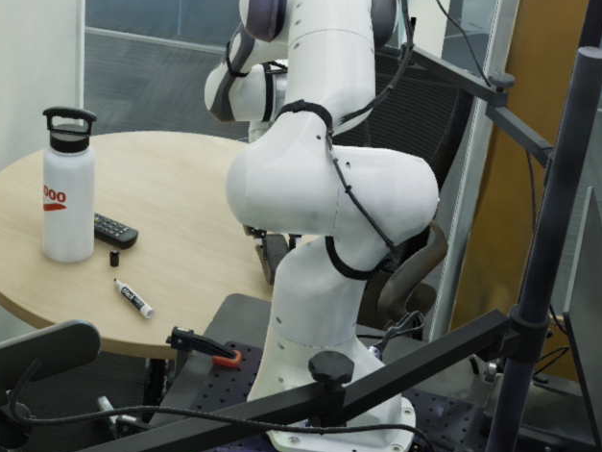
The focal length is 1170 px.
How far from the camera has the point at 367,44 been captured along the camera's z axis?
146.4 centimetres

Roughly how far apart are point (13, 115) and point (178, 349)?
93.2 centimetres

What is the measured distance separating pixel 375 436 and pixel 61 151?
776mm

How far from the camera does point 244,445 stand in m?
1.571

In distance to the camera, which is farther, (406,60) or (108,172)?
(108,172)

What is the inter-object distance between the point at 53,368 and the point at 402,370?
14.42 inches

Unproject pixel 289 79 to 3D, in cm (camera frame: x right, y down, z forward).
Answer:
(-1.4, -18.3, 145.9)

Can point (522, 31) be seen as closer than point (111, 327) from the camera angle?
No

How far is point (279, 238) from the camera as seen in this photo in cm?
209.7

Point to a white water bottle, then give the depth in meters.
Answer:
(69,222), 2.017 meters

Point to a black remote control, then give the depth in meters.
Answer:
(113, 234), 2.118 meters

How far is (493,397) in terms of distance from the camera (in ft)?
5.455

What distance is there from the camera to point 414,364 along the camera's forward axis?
1.055 m

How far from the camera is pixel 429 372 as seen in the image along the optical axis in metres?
1.068

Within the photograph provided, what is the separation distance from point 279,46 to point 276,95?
184 mm

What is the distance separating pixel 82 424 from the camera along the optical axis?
270.4 cm

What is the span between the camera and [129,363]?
9.565ft

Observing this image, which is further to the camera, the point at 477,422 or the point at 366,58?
the point at 477,422

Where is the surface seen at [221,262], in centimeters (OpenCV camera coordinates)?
(-14.4, 6.5, 212.1)
